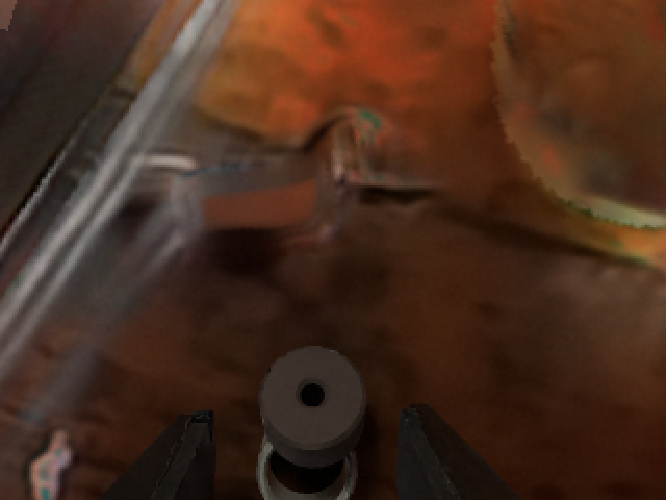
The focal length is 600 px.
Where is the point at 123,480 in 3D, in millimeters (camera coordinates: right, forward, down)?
(-25, 73, 27)

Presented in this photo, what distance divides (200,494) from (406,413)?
0.099ft

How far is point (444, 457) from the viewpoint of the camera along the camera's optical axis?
76 mm

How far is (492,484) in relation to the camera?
69 millimetres

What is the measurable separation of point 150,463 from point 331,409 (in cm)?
3.1

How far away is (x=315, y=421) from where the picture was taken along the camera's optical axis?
3.85 inches

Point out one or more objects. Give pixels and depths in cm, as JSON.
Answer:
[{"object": "thick grey cylinder", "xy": [286, 390], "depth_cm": 10.1}, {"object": "short sleeve", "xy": [271, 492], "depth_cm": 10.9}]

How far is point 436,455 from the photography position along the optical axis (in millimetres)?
77

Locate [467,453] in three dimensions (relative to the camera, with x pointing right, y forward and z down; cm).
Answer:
(1.6, 7.7, 2.5)

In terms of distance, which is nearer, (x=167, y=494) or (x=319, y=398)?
(x=167, y=494)

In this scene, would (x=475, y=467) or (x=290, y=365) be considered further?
(x=290, y=365)

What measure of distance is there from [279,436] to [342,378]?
0.01m

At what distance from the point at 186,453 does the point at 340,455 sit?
0.03 m

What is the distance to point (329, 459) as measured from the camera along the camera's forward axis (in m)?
0.10

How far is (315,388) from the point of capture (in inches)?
4.09

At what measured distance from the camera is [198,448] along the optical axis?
8.2cm

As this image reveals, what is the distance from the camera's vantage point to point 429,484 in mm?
70
